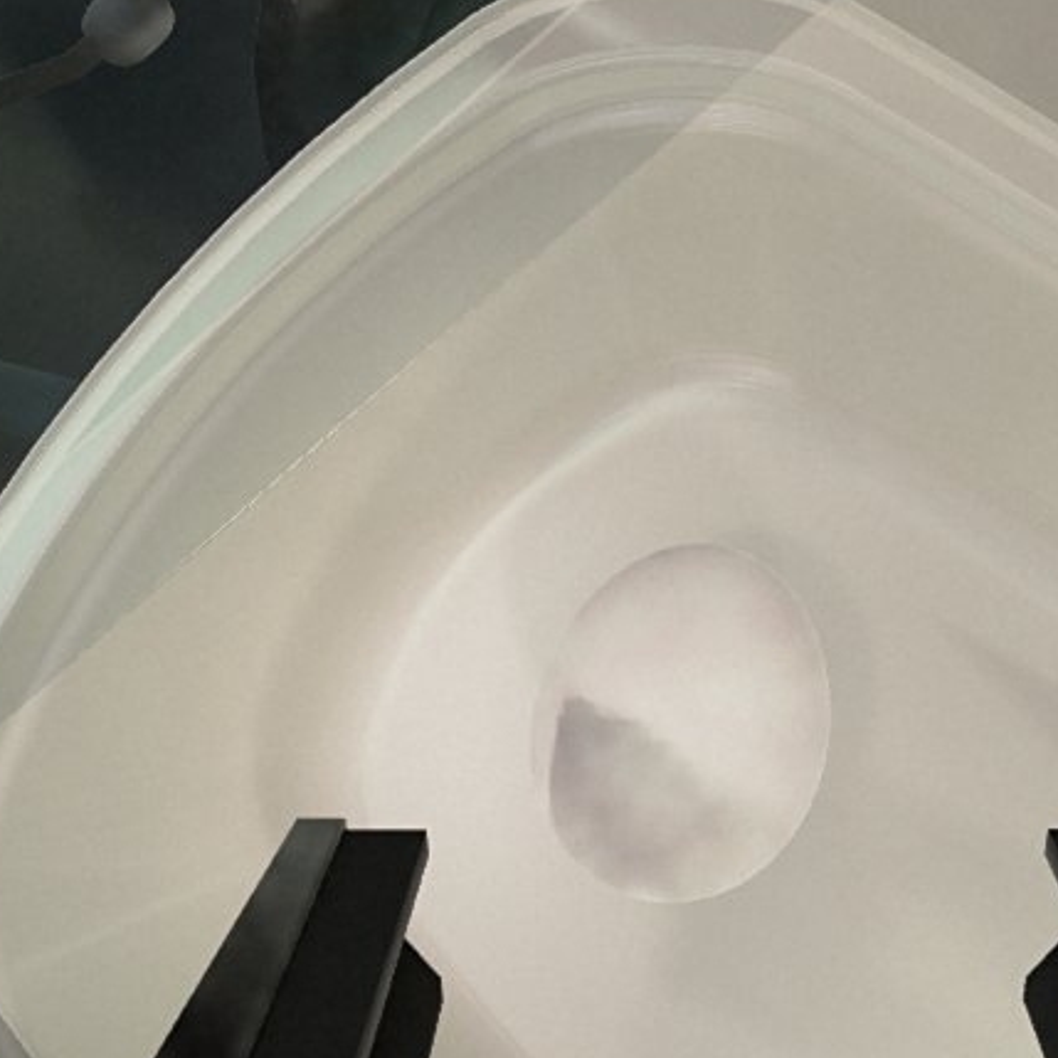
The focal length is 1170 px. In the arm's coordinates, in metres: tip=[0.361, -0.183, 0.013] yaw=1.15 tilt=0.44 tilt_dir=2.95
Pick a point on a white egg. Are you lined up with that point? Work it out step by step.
White egg: pixel (696, 802)
Going straight down, the gripper lands at: (747, 810)
Gap right in the image ≈ -0.006 m
Gap up in the image ≈ 0.002 m
Image right, in the arm's axes = (cos(yaw), sin(yaw)) = (cos(1.15), sin(1.15)) = (0.408, 0.913)
Image up, in the arm's axes = (-sin(yaw), cos(yaw)) = (-0.913, 0.408)
Move = gap right × image right + gap up × image up = -0.006 × (0.408, 0.913) + 0.002 × (-0.913, 0.408) = (-0.004, -0.005) m
Goal = tip + move = (0.361, -0.183) + (-0.004, -0.005) = (0.357, -0.188) m
Distance to move = √((-0.004)² + (-0.005)²) = 0.006 m
Lined up (within 0.02 m)? 0.006 < 0.02, so yes
